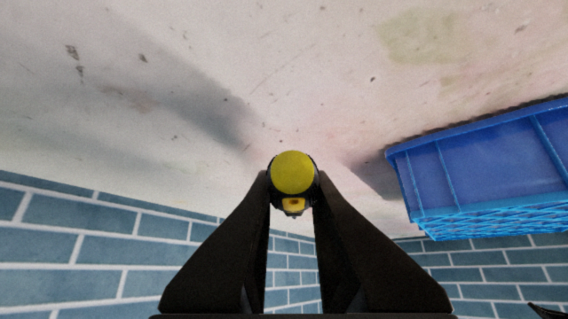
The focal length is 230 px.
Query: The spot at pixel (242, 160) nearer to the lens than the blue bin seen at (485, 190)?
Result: No.
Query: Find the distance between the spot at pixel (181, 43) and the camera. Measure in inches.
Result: 4.4 in.
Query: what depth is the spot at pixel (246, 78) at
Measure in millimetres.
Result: 131 mm.
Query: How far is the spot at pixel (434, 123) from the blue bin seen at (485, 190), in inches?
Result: 2.2 in.
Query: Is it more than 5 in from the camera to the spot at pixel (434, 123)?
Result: Yes.
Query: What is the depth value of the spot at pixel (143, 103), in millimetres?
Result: 148 mm.
